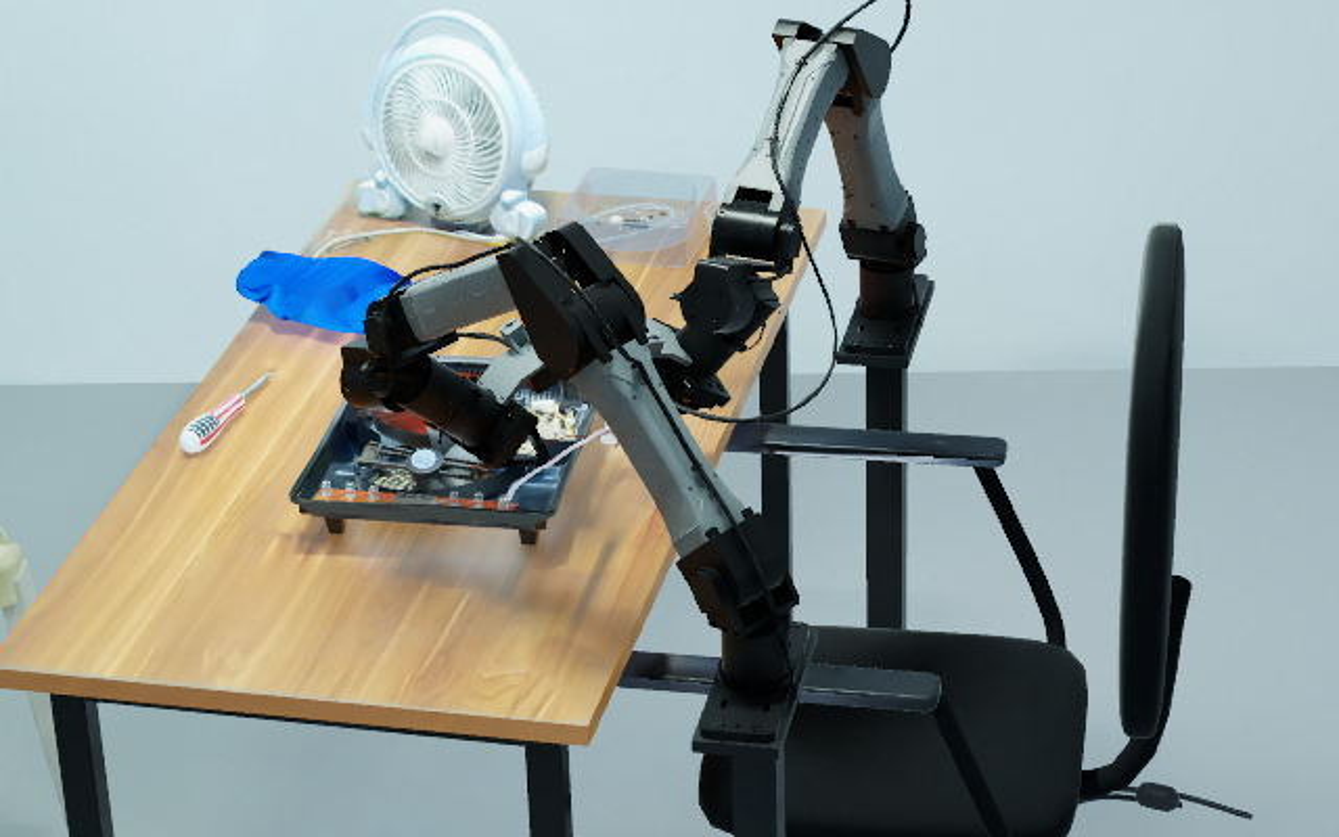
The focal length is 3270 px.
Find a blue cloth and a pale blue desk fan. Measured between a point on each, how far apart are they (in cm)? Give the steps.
Blue cloth: pixel (287, 281), depth: about 377.0 cm
Pale blue desk fan: pixel (425, 132), depth: about 392.7 cm
Gap across the image: about 23.7 cm
Depth gap = 392.7 - 377.0 = 15.7 cm
Total distance = sqrt(gap across the image^2 + depth gap^2) = sqrt(23.7^2 + 15.7^2) = 28.4 cm
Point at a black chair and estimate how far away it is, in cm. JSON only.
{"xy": [957, 708], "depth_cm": 350.1}
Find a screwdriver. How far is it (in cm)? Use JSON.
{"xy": [189, 440], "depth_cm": 346.0}
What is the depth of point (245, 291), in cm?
375.6
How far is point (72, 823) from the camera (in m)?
3.212
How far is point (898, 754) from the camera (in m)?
3.425
